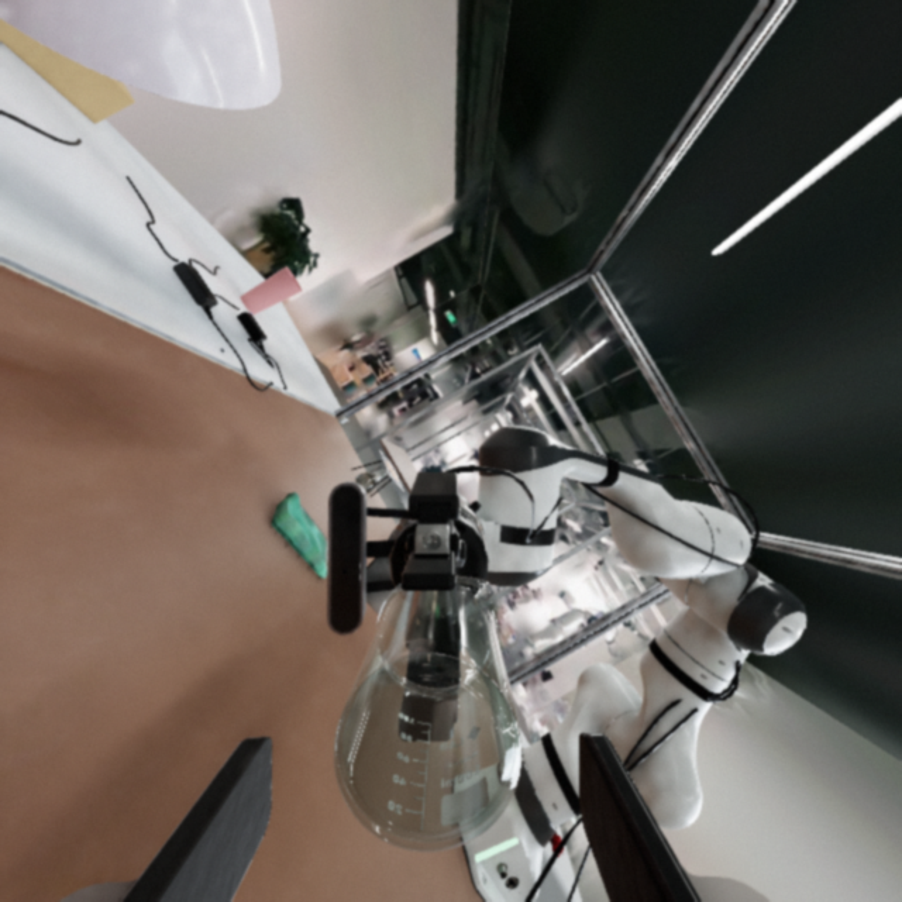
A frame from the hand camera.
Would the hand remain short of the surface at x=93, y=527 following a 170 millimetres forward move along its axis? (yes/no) Yes
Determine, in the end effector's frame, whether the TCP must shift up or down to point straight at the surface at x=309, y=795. Down
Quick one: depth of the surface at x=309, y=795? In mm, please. 360 millimetres
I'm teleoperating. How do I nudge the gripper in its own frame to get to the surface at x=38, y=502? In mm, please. Left 321 millimetres, up 43 millimetres, forward 182 millimetres
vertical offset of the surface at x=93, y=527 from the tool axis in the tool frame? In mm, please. Up 18 millimetres
